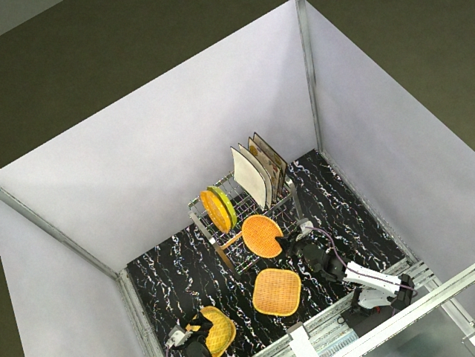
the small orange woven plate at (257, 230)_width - 0.6 feet
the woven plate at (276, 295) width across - 0.7 feet
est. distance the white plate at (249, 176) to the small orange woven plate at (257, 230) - 0.8 feet
